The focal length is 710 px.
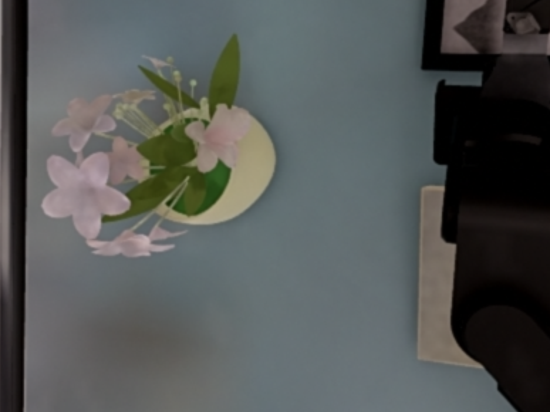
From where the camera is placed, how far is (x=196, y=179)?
2.157ft

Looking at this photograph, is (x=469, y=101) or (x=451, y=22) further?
(x=451, y=22)

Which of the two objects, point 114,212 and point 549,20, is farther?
point 114,212

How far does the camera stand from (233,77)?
610mm

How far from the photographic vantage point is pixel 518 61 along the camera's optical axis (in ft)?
1.464

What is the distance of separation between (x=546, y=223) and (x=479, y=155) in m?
0.064

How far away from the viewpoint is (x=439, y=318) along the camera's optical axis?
0.644 meters

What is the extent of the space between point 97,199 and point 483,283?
0.328 metres

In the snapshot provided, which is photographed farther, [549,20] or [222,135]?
[222,135]

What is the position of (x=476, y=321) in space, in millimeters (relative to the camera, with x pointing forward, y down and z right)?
(417, 64, 112)

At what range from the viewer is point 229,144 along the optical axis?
624mm

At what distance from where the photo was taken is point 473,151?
44.4 cm

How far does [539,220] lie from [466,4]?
298 mm

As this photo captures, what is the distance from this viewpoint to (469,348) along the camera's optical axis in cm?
42.4

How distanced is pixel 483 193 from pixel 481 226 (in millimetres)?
18

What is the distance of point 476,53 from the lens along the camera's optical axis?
636 mm

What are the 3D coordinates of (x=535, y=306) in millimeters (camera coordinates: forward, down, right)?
(416, 55, 144)

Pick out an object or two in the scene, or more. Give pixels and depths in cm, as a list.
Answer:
- flower pot [174,175]: 64.3 cm
